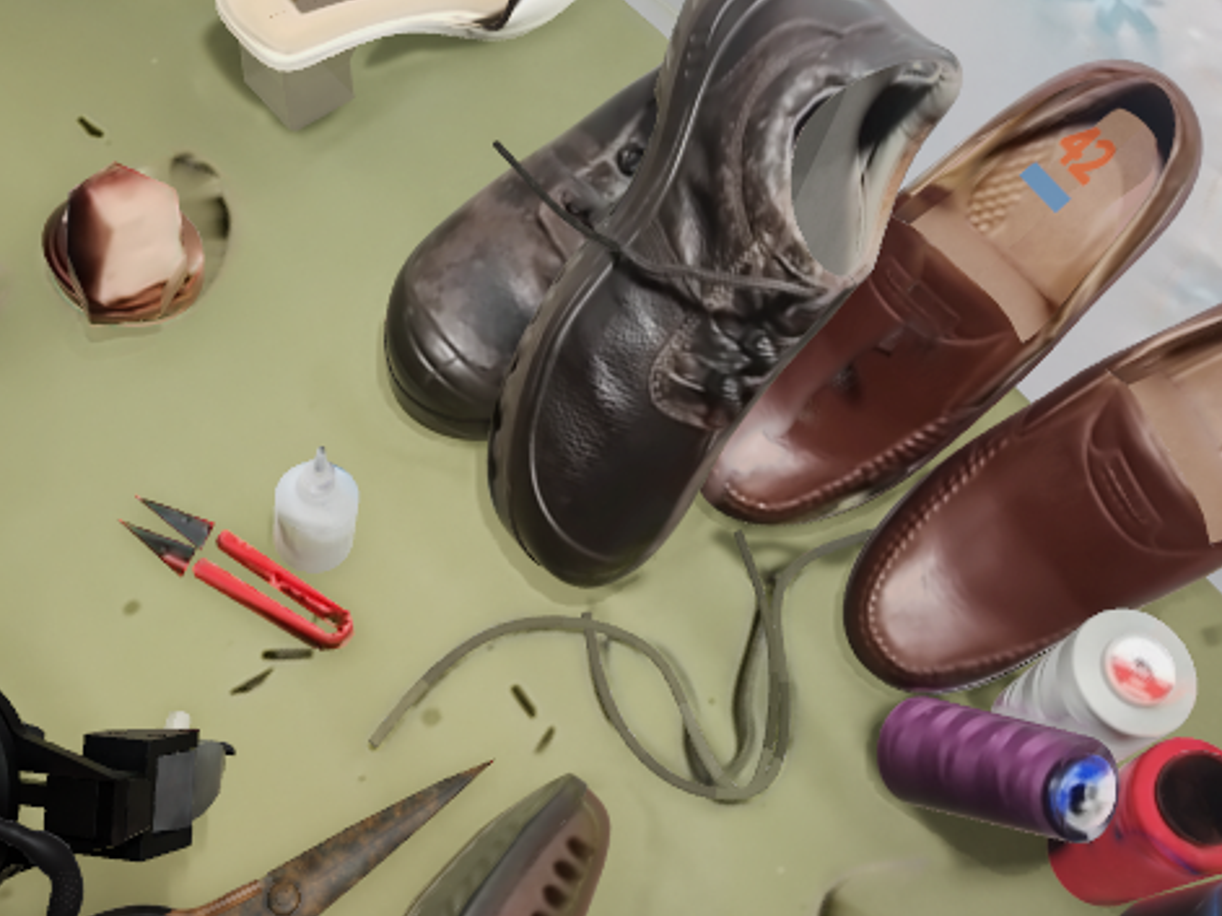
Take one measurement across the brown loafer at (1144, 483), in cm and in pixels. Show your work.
Real size: about 10.1 cm
Edges: (1087, 368), (1194, 583)
Size in pixels = sqrt((1194 - 1087)^2 + (583 - 368)^2) = 240 px
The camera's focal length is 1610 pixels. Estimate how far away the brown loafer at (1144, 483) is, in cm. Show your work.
Depth = focal length * real size / size in pixels = 1610 * 10.1 / 240 = 67.8 cm
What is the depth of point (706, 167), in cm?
65.2
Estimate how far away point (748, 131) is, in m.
0.64
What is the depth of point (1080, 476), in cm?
69.3
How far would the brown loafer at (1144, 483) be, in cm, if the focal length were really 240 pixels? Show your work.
Depth = focal length * real size / size in pixels = 240 * 10.1 / 240 = 10.1 cm
